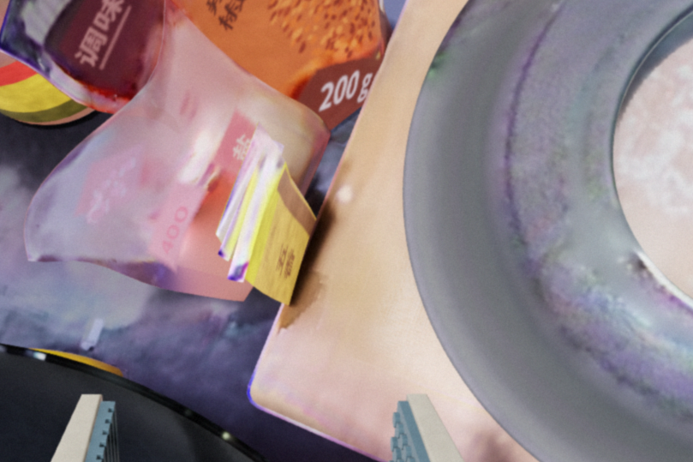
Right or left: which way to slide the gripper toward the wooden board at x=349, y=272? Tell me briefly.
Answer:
The wooden board? right.
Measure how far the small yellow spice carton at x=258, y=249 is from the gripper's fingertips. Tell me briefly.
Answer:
I'd put it at 16.7 cm.
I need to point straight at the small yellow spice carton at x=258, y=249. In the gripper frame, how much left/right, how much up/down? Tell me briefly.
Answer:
Move 0.6 cm right and 2.2 cm down.
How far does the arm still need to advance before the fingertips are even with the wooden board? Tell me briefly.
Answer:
24.0 cm.
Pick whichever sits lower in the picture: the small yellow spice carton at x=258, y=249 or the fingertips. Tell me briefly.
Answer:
In the picture, the fingertips appear lower than the small yellow spice carton at x=258, y=249.
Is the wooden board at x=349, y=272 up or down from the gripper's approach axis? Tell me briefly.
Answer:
Shift down.
